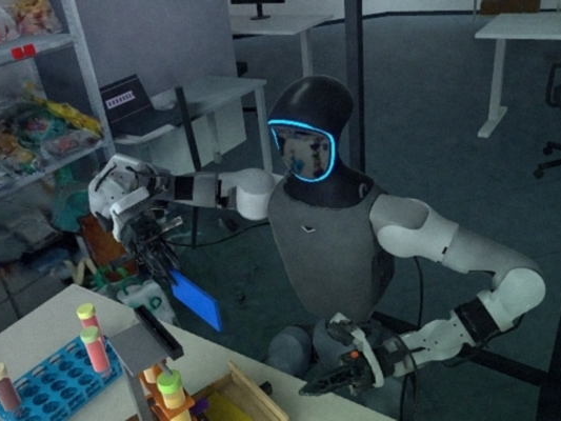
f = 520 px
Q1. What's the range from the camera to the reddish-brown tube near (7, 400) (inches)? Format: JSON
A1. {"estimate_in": 34.6}

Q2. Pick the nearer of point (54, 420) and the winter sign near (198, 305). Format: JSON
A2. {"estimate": "winter sign near (198, 305)"}

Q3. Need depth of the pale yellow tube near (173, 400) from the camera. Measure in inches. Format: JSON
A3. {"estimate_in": 27.6}

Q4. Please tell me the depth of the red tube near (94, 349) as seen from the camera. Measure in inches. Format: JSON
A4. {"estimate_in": 36.5}

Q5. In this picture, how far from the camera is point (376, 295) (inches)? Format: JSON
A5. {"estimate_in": 36.5}

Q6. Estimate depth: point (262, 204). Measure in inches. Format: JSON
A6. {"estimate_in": 36.7}

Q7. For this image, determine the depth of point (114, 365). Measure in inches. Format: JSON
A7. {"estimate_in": 38.0}

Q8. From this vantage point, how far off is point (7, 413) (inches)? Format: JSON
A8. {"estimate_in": 34.9}

